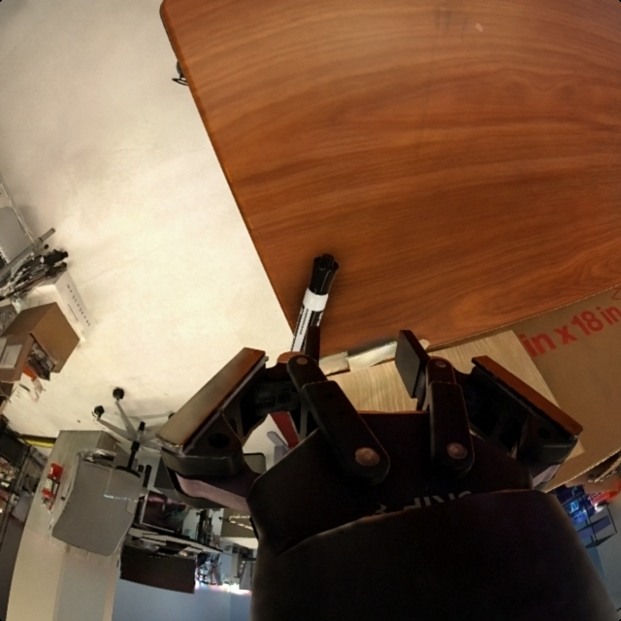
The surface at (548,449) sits 2.7 inches from the camera.
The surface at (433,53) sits 5.0 inches from the camera.
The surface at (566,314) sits 10.0 inches from the camera.
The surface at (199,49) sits 4.9 inches from the camera.
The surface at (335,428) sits 3.1 inches from the camera.
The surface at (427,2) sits 4.1 inches from the camera.
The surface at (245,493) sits 2.7 inches from the camera.
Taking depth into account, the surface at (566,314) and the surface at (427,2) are 12.9 inches apart.
